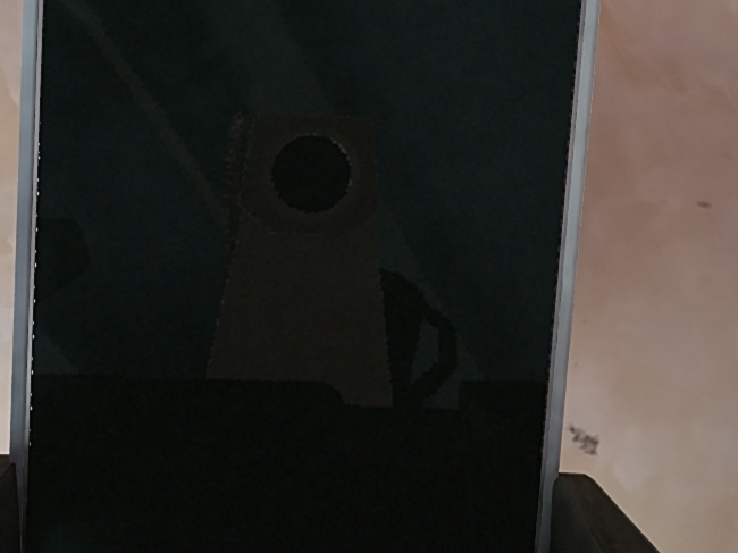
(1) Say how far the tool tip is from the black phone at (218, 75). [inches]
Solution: 2.4
